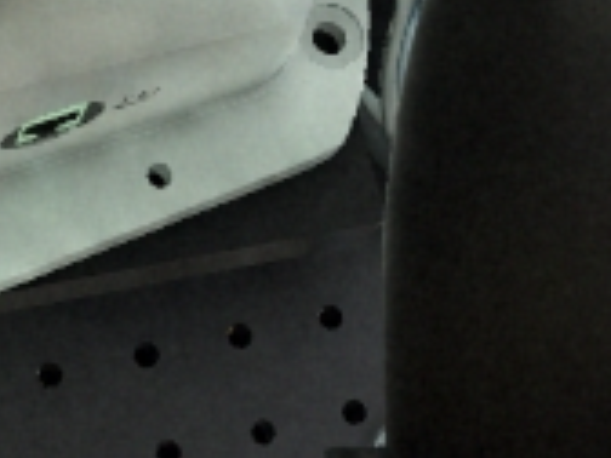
Operator: depth of the spot at x=423, y=63
In cm, please. Tell me briefly.
Robot: Somewhere near 16.7 cm.
Operator: depth of the spot at x=300, y=172
In cm, please. Tell me briefly.
Robot: Somewhere near 41.9 cm.
Operator: depth of the spot at x=245, y=281
In cm, please. Tell me briefly.
Robot: Somewhere near 45.4 cm.
Operator: depth of the spot at x=583, y=383
In cm, please. Tell me briefly.
Robot: Somewhere near 14.9 cm.
Operator: depth of the spot at x=132, y=230
In cm, please. Tell me briefly.
Robot: Somewhere near 39.6 cm.
Operator: depth of the spot at x=183, y=136
In cm, please. Tell me briefly.
Robot: Somewhere near 40.4 cm.
Operator: How much distance separates the camera from the spot at x=220, y=285 in cm? Tell me briefly.
Robot: Looks like 45.2 cm.
